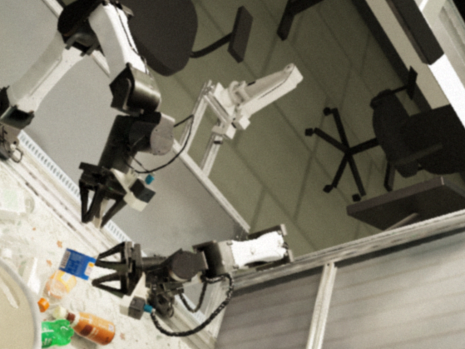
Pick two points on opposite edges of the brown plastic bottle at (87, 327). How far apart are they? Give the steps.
True span ≈ 5.8 cm
Edges: (83, 337), (93, 314)
Span in pixels = √((93 - 83)² + (337 - 314)²) = 25 px
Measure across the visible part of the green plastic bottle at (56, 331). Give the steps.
True span ≈ 6.0 cm
Edges: (55, 320), (58, 346)
Span in pixels = √((58 - 55)² + (346 - 320)²) = 26 px
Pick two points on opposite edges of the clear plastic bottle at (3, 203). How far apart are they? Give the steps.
True span ≈ 7.6 cm
Edges: (2, 219), (6, 185)
Span in pixels = √((6 - 2)² + (219 - 185)²) = 34 px
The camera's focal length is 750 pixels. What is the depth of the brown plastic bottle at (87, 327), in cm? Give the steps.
Distance from the camera = focal length · true span / span in pixels = 750 · 5.8 / 25 = 174.0 cm
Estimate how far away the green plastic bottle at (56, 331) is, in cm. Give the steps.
Distance from the camera = focal length · true span / span in pixels = 750 · 6.0 / 26 = 173.1 cm
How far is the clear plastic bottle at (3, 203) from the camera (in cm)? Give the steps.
Distance from the camera = focal length · true span / span in pixels = 750 · 7.6 / 34 = 167.6 cm
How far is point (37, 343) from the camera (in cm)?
132.4
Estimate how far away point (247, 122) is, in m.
2.271
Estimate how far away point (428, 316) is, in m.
1.741
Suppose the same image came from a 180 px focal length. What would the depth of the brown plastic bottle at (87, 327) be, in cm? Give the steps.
Distance from the camera = focal length · true span / span in pixels = 180 · 5.8 / 25 = 41.8 cm
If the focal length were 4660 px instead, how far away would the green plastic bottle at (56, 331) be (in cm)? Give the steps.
Distance from the camera = focal length · true span / span in pixels = 4660 · 6.0 / 26 = 1075.4 cm
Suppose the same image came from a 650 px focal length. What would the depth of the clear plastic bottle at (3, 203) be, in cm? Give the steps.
Distance from the camera = focal length · true span / span in pixels = 650 · 7.6 / 34 = 145.3 cm
